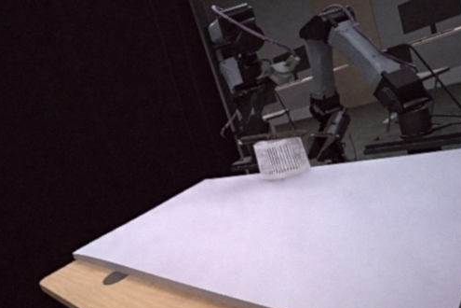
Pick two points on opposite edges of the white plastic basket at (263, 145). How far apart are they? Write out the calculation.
True size ≈ 9.5 cm
Edge pixels: (278, 140), (286, 177)
Size in the image = √((286 - 278)² + (177 - 140)²) = 38 px
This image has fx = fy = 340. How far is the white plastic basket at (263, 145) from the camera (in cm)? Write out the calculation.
Distance from the camera = focal length · true size / size in the image = 340 · 9.5 / 38 = 85.0 cm
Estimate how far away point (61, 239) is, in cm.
152.5
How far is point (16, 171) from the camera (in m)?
1.456
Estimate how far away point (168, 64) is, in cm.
201.9
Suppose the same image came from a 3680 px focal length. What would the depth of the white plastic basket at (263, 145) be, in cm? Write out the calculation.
Distance from the camera = focal length · true size / size in the image = 3680 · 9.5 / 38 = 920.0 cm
